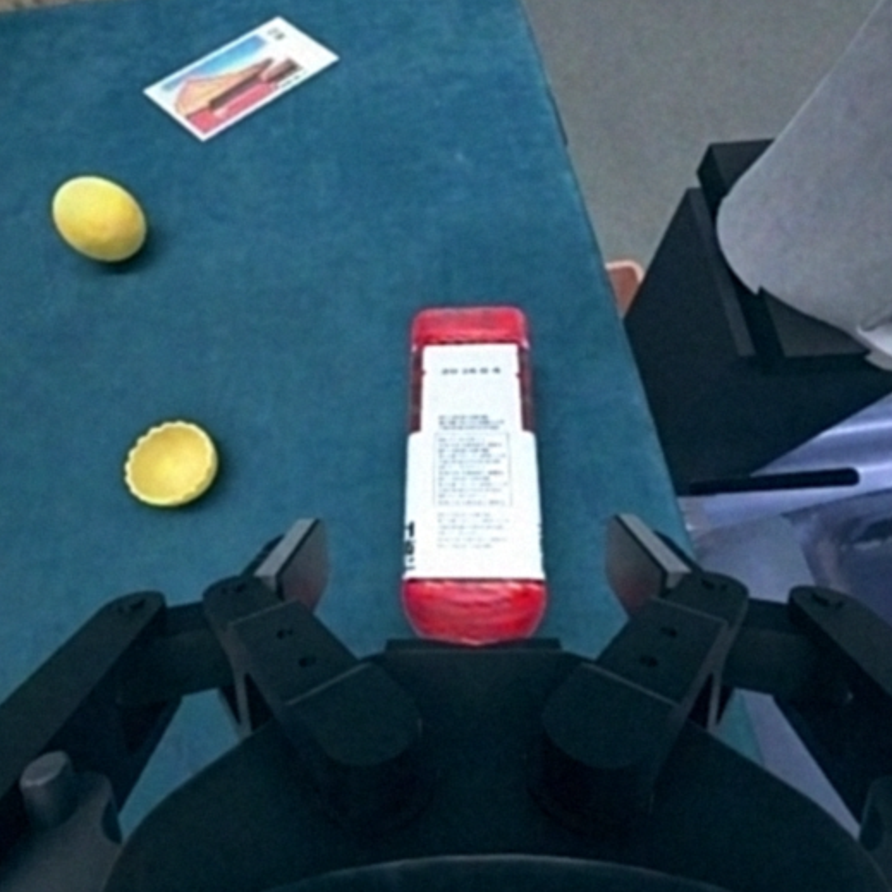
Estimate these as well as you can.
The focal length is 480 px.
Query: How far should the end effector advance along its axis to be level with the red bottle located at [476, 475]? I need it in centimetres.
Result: Around 5.7 cm to go.
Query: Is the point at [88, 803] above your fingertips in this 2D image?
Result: No.
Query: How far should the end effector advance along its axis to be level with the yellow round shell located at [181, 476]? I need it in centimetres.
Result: Around 11.8 cm to go.
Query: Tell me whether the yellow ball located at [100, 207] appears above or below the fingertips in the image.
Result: The yellow ball located at [100, 207] appears above the fingertips in the image.
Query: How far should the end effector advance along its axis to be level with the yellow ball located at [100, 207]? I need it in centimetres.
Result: Around 18.3 cm to go.
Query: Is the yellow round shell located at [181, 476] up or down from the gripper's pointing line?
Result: In the end effector's frame, the vertical direction toward the yellow round shell located at [181, 476] is down.
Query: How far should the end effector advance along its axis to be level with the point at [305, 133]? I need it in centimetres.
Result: Around 28.8 cm to go.
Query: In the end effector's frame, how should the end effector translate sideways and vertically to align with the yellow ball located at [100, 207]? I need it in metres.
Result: Move the gripper 0.228 m to the left and 0.140 m up.
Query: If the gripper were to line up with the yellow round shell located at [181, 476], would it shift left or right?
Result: Hmm, left.
